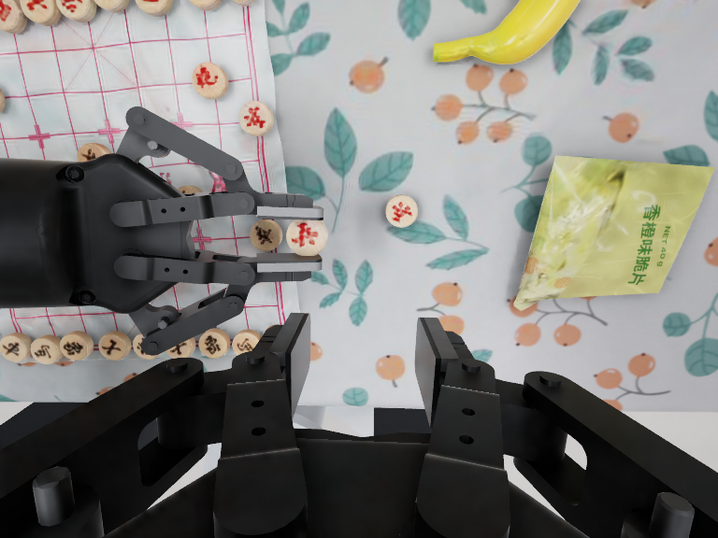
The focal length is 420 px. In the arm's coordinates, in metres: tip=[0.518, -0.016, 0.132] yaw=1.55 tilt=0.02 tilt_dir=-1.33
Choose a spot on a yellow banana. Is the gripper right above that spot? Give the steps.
Yellow banana: at (534, 29)
Going straight down, the gripper lands at: (370, 245)
Offset right in the image ≈ 0.101 m
Offset up in the image ≈ 0.151 m
Image right, in the arm's axes = (cos(yaw), sin(yaw)) = (cos(1.55), sin(1.55)) = (0.021, 1.000)
Image up, in the arm's axes = (-sin(yaw), cos(yaw)) = (-1.000, 0.021)
Move = offset right · image right + offset up · image up = 0.101 · (0.021, 1.000) + 0.151 · (-1.000, 0.021) = (-0.149, 0.104) m
Goal = tip + move = (0.518, -0.016) + (-0.149, 0.104) = (0.369, 0.088) m
Length of the move = √((-0.149)² + 0.104²) = 0.182 m
Lined up (within 0.02 m)? 0.182 ≥ 0.02, so no
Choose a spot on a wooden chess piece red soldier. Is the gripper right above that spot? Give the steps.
Wooden chess piece red soldier: at (313, 242)
Going straight down, the gripper lands at: (370, 245)
Offset right in the image ≈ -0.033 m
Offset up in the image ≈ 0.017 m
Image right, in the arm's axes = (cos(yaw), sin(yaw)) = (cos(1.55), sin(1.55)) = (0.021, 1.000)
Image up, in the arm's axes = (-sin(yaw), cos(yaw)) = (-1.000, 0.021)
Move = offset right · image right + offset up · image up = -0.033 · (0.021, 1.000) + 0.017 · (-1.000, 0.021) = (-0.018, -0.033) m
Goal = tip + move = (0.518, -0.016) + (-0.018, -0.033) = (0.500, -0.049) m
Length of the move = √((-0.018)² + (-0.033)²) = 0.038 m
Lined up (within 0.02 m)? 0.038 ≥ 0.02, so no
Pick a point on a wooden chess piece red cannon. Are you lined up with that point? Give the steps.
Wooden chess piece red cannon: at (203, 74)
Going straight down, the gripper lands at: (370, 245)
Offset right in the image ≈ -0.125 m
Offset up in the image ≈ 0.123 m
Image right, in the arm's axes = (cos(yaw), sin(yaw)) = (cos(1.55), sin(1.55)) = (0.021, 1.000)
Image up, in the arm's axes = (-sin(yaw), cos(yaw)) = (-1.000, 0.021)
Move = offset right · image right + offset up · image up = -0.125 · (0.021, 1.000) + 0.123 · (-1.000, 0.021) = (-0.126, -0.122) m
Goal = tip + move = (0.518, -0.016) + (-0.126, -0.122) = (0.392, -0.138) m
Length of the move = √((-0.126)² + (-0.122)²) = 0.175 m
Lined up (within 0.02 m)? 0.175 ≥ 0.02, so no
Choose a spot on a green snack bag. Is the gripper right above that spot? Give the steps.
Green snack bag: at (592, 238)
Going straight down, the gripper lands at: (370, 245)
Offset right in the image ≈ 0.163 m
Offset up in the image ≈ 0.015 m
Image right, in the arm's axes = (cos(yaw), sin(yaw)) = (cos(1.55), sin(1.55)) = (0.021, 1.000)
Image up, in the arm's axes = (-sin(yaw), cos(yaw)) = (-1.000, 0.021)
Move = offset right · image right + offset up · image up = 0.163 · (0.021, 1.000) + 0.015 · (-1.000, 0.021) = (-0.012, 0.163) m
Goal = tip + move = (0.518, -0.016) + (-0.012, 0.163) = (0.506, 0.147) m
Length of the move = √((-0.012)² + 0.163²) = 0.163 m
Lined up (within 0.02 m)? 0.163 ≥ 0.02, so no
